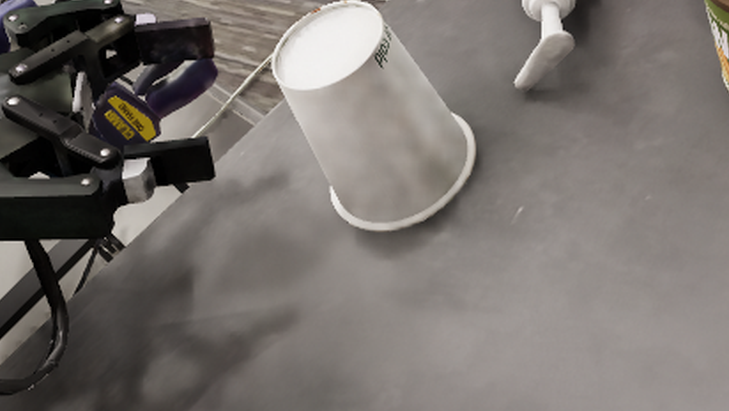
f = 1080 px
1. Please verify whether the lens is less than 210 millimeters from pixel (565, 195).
nope
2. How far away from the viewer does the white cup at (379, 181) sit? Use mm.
514 millimeters
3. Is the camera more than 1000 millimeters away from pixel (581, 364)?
nope
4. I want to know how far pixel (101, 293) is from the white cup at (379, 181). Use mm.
182 millimeters
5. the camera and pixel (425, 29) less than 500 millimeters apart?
nope
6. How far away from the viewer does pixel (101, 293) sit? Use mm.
596 millimeters
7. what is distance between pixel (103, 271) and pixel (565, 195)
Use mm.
264 millimeters
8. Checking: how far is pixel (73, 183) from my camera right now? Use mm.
457 millimeters
